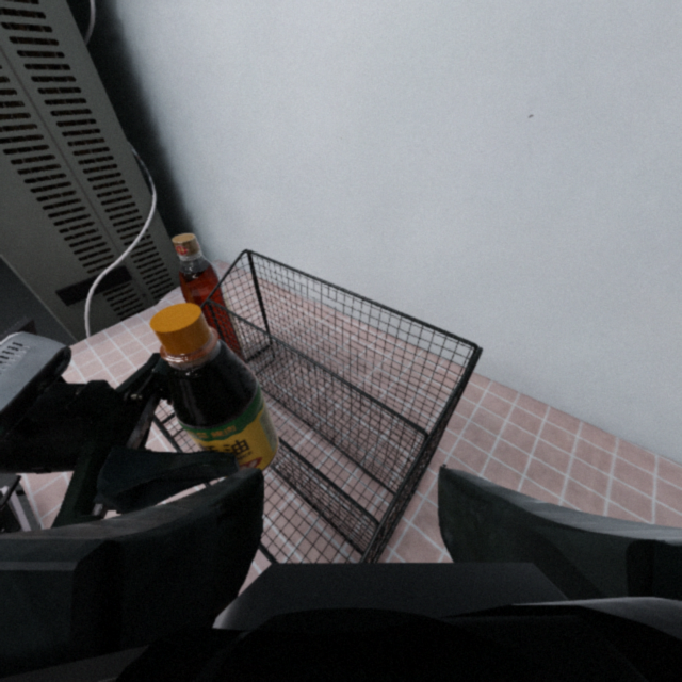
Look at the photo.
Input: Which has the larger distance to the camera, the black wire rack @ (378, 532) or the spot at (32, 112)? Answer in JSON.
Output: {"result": "spot at (32, 112)"}
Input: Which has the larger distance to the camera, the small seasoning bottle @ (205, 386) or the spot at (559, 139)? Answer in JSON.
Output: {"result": "spot at (559, 139)"}
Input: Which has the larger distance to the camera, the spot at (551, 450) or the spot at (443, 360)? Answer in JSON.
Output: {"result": "spot at (443, 360)"}
